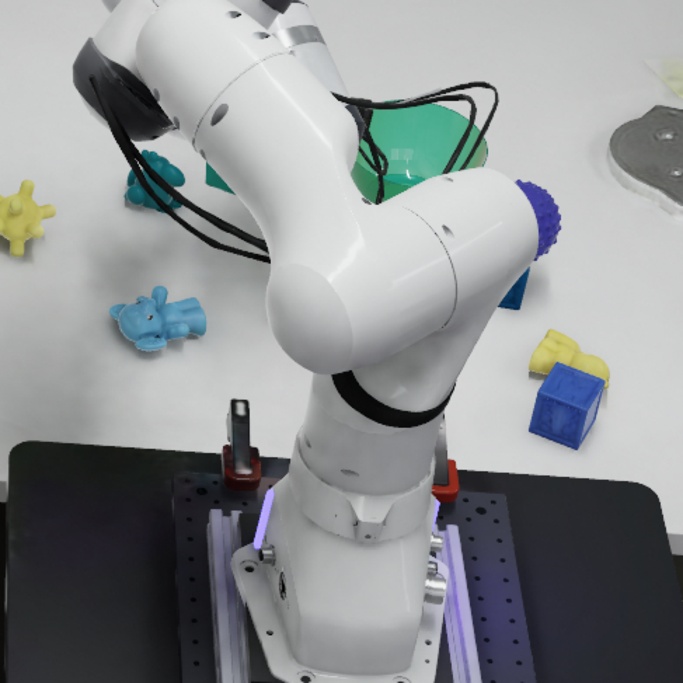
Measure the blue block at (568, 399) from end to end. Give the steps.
True span: about 7.6 cm
Edge pixels: (552, 441), (580, 370)
Apparent span = sqrt((580 - 552)^2 + (441 - 370)^2) = 76 px
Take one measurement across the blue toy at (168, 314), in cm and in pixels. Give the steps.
True span: about 8.7 cm
Edge pixels: (120, 329), (200, 305)
Apparent span = sqrt((200 - 120)^2 + (329 - 305)^2) = 84 px
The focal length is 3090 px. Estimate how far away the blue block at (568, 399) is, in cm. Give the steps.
Distance = focal length * true span / apparent span = 3090 * 7.6 / 76 = 309.0 cm
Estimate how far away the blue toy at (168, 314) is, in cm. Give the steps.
Distance = focal length * true span / apparent span = 3090 * 8.7 / 84 = 320.0 cm
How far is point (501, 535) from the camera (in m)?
2.766
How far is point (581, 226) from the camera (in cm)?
333.7
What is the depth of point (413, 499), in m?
2.531
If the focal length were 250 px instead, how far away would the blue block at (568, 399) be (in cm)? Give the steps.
Distance = focal length * true span / apparent span = 250 * 7.6 / 76 = 25.0 cm
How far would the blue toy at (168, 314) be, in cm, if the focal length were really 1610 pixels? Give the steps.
Distance = focal length * true span / apparent span = 1610 * 8.7 / 84 = 166.7 cm
